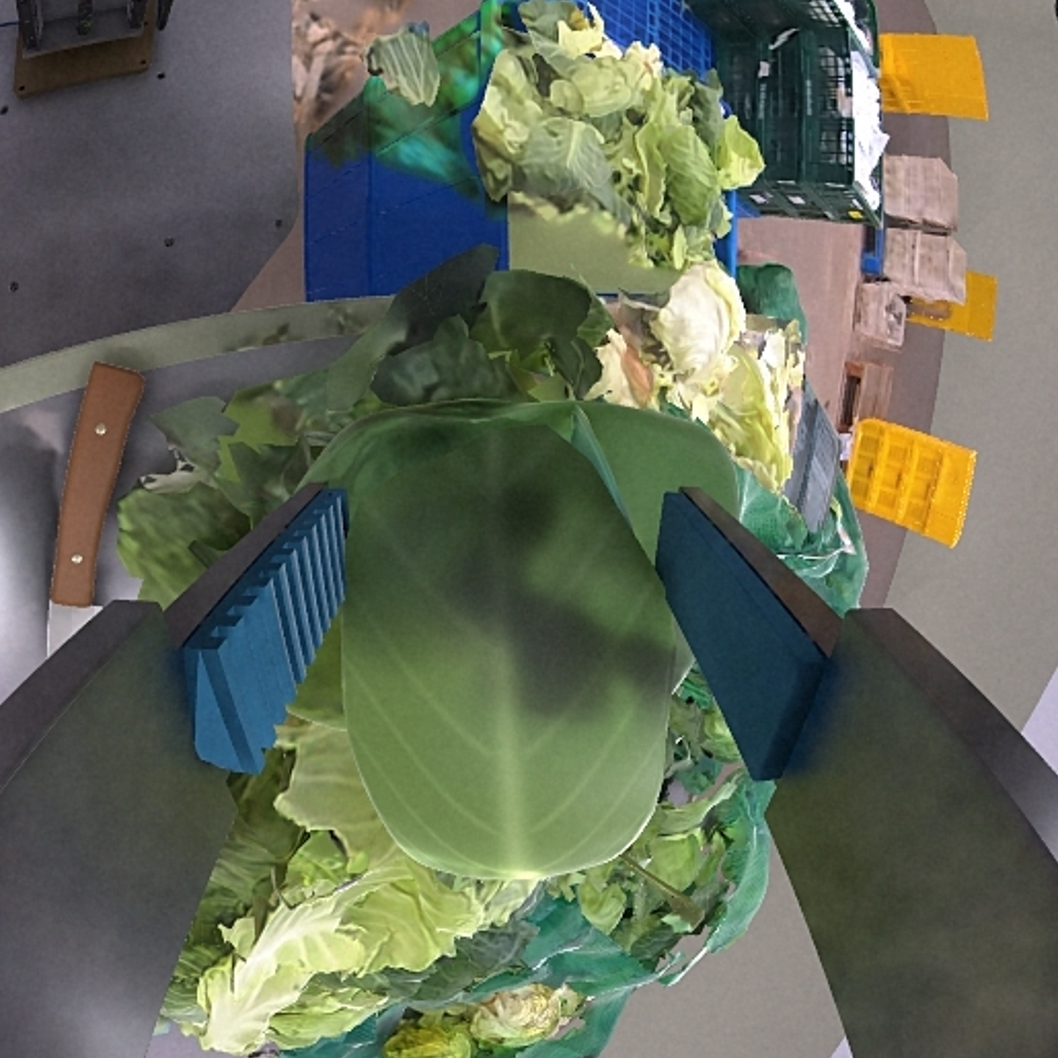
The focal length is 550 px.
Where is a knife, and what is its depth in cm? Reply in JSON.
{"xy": [81, 526], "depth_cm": 18.2}
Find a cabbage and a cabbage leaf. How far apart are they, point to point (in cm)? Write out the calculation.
Cabbage: pixel (446, 1056), depth ~ 50.7 cm
Cabbage leaf: pixel (543, 586), depth ~ 8.2 cm
Difference in the image plane ~ 62.6 cm
Depth difference = 50.7 - 8.2 = 42.5 cm
Distance = sqrt(difference in the image plane**2 + depth difference**2) = sqrt(62.6**2 + 42.5**2) = 75.7 cm
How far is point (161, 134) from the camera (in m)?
0.395
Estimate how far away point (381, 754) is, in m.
0.095
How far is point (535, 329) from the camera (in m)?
0.242
